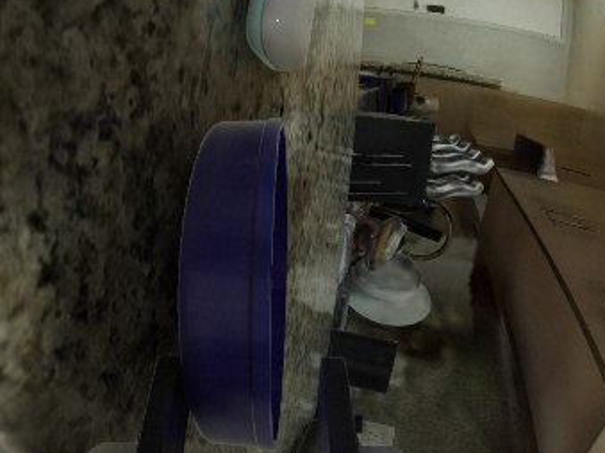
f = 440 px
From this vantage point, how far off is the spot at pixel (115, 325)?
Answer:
Roughly 12.1 centimetres from the viewpoint.
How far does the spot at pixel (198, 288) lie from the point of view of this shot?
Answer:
Its depth is about 9.8 centimetres.
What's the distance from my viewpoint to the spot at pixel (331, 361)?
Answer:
It's 10.7 centimetres away.
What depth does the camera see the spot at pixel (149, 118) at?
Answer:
About 12.2 centimetres.
